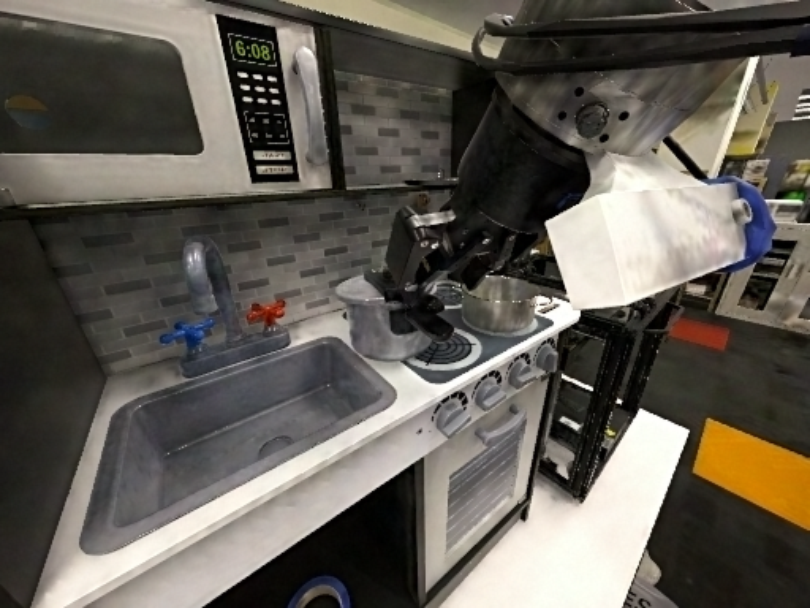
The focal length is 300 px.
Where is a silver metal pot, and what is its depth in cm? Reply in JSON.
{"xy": [503, 296], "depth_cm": 52.9}
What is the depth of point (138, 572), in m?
0.19
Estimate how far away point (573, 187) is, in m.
0.15
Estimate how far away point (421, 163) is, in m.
0.56
